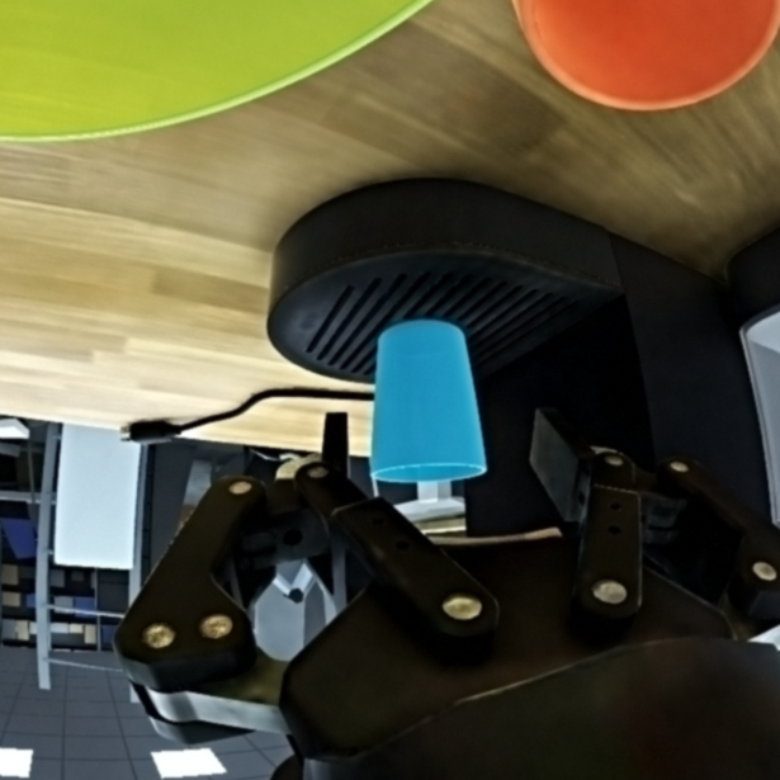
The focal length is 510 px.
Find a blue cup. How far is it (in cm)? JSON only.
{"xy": [411, 421], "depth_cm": 16.5}
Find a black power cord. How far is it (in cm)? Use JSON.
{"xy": [147, 429], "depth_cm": 41.4}
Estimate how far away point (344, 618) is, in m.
0.08
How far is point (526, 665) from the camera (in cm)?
6.8
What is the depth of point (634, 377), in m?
0.15
